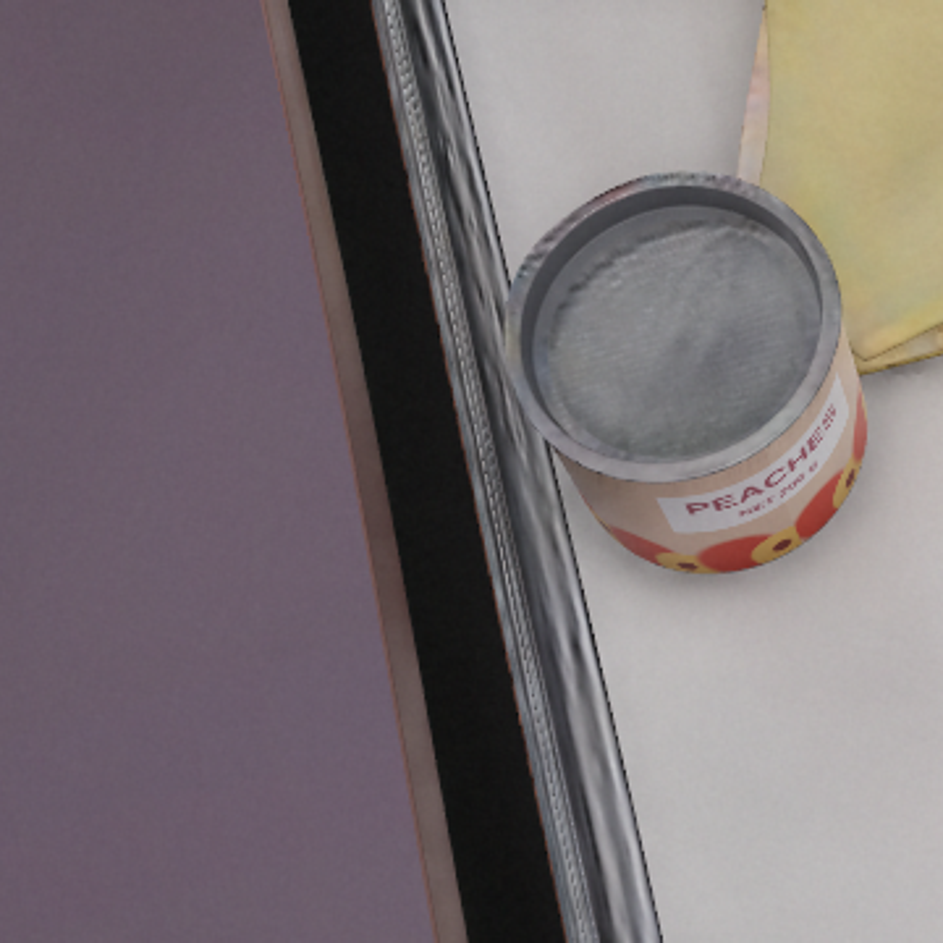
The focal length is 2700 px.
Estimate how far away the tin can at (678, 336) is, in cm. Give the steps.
Real size: about 8.2 cm
Endpoints: (589, 202), (812, 536)
Size in the image = sqrt((812 - 589)^2 + (536 - 202)^2) = 402 px
Depth = focal length * real size / size in the image = 2700 * 8.2 / 402 = 55.1 cm
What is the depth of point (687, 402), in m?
0.523
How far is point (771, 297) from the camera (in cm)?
52.9
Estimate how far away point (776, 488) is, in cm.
53.0
